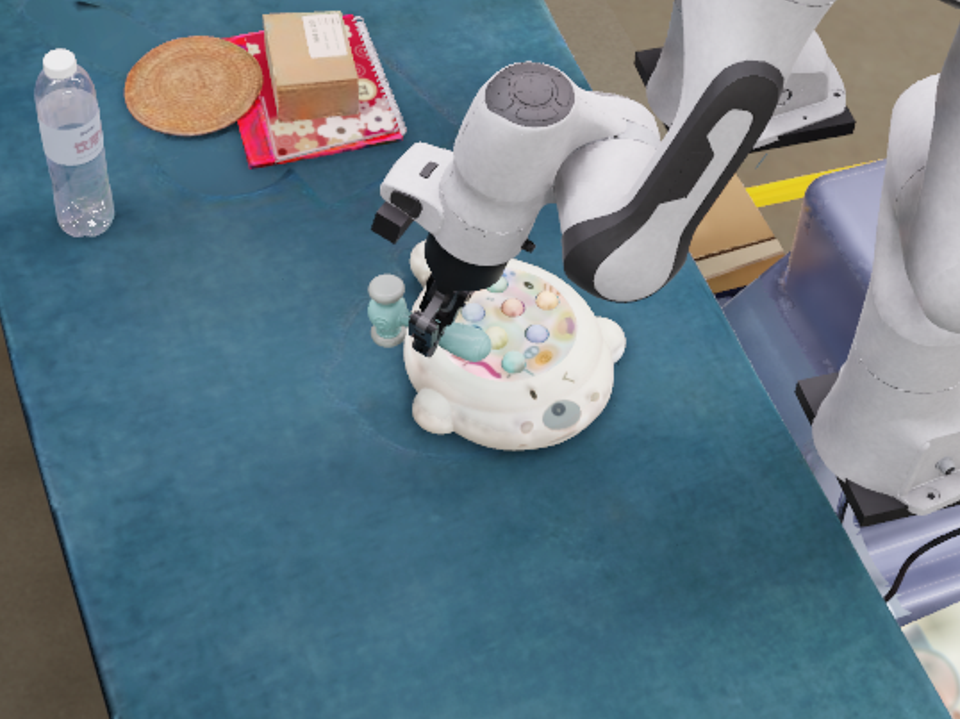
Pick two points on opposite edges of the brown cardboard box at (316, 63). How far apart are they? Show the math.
True size ≈ 9.2 cm
Edge pixels: (269, 69), (353, 60)
Size in the image = √((353 - 269)² + (69 - 60)²) = 84 px
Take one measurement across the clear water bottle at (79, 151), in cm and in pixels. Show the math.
True size ≈ 5.7 cm
Edge pixels: (46, 157), (103, 147)
Size in the image = √((103 - 46)² + (157 - 147)²) = 58 px
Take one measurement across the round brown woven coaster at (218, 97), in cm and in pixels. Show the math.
True size ≈ 15.5 cm
Edge pixels: (124, 85), (262, 85)
Size in the image = 262 - 124 = 138 px
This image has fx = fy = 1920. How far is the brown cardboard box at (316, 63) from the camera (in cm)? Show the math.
Distance = focal length · true size / size in the image = 1920 · 9.2 / 84 = 210.3 cm
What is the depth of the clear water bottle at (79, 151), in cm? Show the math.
Distance = focal length · true size / size in the image = 1920 · 5.7 / 58 = 188.7 cm
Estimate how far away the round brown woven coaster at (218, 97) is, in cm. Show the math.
Distance = focal length · true size / size in the image = 1920 · 15.5 / 138 = 215.7 cm
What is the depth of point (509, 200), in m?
1.574
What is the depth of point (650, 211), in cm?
150.0
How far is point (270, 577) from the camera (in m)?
1.768
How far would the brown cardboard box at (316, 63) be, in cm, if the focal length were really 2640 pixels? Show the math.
Distance = focal length · true size / size in the image = 2640 · 9.2 / 84 = 289.1 cm
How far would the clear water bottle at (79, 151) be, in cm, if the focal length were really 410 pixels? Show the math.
Distance = focal length · true size / size in the image = 410 · 5.7 / 58 = 40.3 cm
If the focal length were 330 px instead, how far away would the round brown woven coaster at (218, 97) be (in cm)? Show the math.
Distance = focal length · true size / size in the image = 330 · 15.5 / 138 = 37.1 cm
